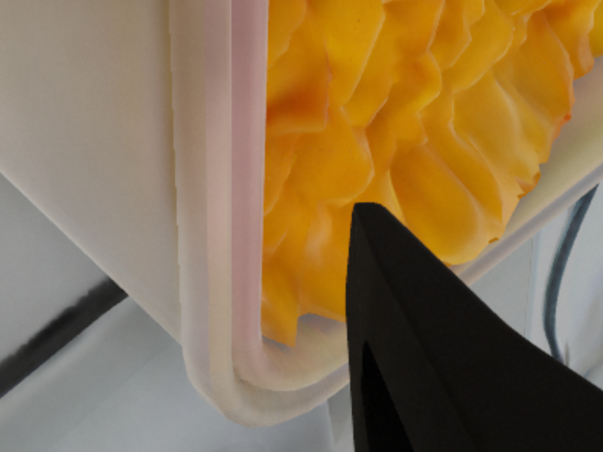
3D distance between the spot at (200, 203) and the spot at (599, 35): 178 millimetres
which nearer the spot at (524, 361) or the spot at (370, 111): The spot at (524, 361)
the spot at (599, 35) camera depth: 288 millimetres
3D dist the spot at (478, 152) to the spot at (370, 111): 48 millimetres
closer one (the spot at (478, 152), the spot at (127, 289)): The spot at (127, 289)
